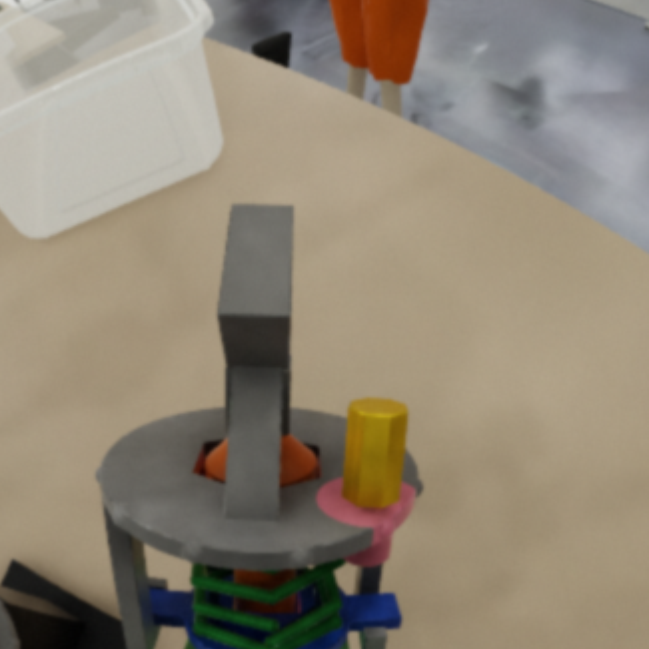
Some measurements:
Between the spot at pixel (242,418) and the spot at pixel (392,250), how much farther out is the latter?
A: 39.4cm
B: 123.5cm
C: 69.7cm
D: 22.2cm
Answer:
D: 22.2cm
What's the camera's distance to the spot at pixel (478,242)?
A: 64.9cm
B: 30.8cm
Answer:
B: 30.8cm
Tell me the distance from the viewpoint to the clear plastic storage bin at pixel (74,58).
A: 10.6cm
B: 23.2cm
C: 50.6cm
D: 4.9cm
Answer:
C: 50.6cm
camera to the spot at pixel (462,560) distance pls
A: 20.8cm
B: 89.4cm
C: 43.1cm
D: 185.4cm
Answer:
A: 20.8cm
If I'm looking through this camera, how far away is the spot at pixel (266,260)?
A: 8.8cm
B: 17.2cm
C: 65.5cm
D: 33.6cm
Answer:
A: 8.8cm
